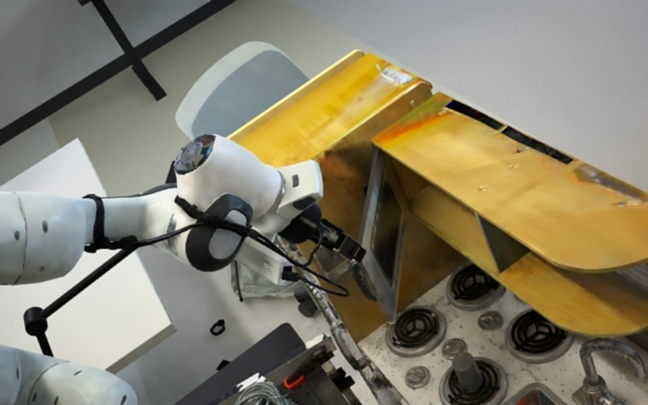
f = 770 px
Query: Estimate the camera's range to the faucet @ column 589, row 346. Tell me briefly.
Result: About 1.22 m from the camera.
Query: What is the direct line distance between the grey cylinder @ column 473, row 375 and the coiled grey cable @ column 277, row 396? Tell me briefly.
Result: Around 0.37 m, point to point.
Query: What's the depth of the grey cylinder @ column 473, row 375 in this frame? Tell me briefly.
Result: About 1.43 m.
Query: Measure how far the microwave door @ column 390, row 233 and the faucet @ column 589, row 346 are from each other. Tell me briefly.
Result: Just about 0.40 m.
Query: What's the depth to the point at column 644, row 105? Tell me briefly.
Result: Looks like 2.77 m.
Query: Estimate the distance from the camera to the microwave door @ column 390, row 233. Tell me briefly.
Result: Approximately 1.42 m.
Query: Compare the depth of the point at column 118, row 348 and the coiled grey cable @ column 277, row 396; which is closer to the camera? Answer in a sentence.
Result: It looks like the coiled grey cable @ column 277, row 396 is nearer.
